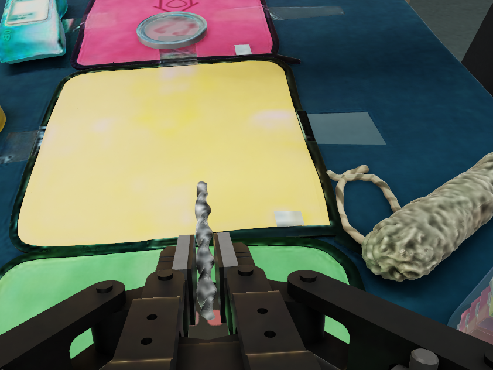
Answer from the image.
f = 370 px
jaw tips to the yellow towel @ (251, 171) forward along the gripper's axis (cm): 21.2
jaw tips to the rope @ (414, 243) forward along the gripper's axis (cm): 9.0
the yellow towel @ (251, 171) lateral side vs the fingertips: right
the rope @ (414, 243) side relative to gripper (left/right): right
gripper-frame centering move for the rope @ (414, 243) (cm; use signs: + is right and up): (14.6, -2.9)
